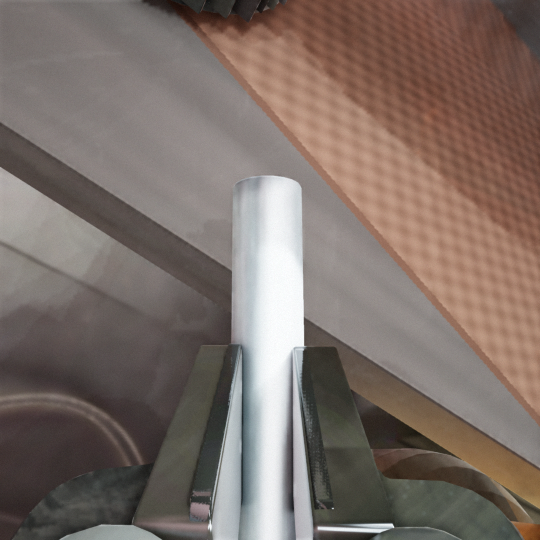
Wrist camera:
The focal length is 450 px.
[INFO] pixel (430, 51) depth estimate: 29.1 cm
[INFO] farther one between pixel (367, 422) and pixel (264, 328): Pixel (367, 422)
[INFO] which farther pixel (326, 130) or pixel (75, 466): Pixel (75, 466)
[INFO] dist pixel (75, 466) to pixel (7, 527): 5.4 cm
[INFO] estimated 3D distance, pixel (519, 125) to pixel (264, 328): 33.3 cm
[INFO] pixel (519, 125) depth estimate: 32.4 cm
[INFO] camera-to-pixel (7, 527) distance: 30.9 cm
